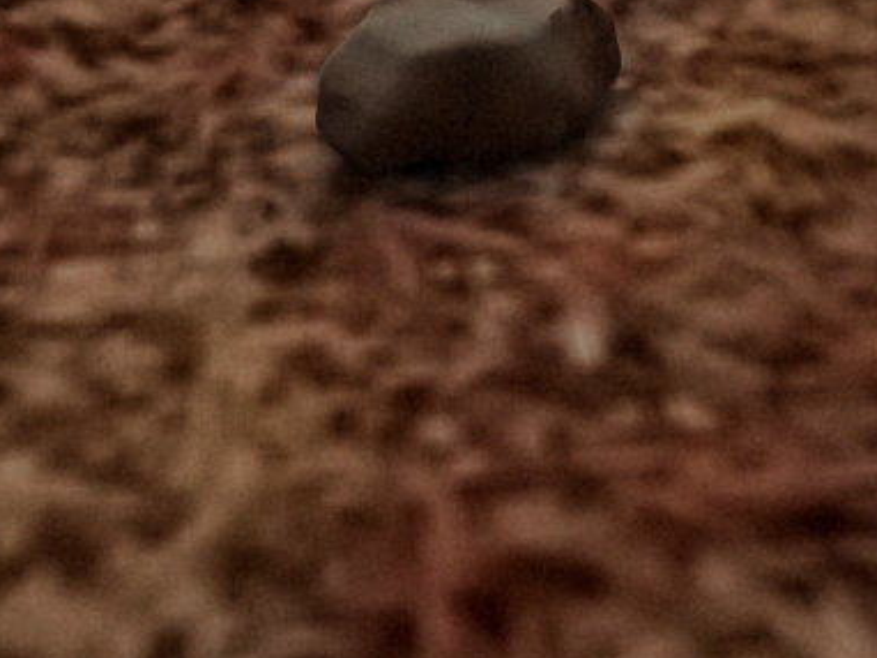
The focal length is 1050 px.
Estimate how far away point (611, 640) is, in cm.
9.3
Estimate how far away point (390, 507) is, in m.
0.108
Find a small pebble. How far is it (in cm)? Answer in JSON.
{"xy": [452, 86], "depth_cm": 13.3}
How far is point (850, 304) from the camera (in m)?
0.123
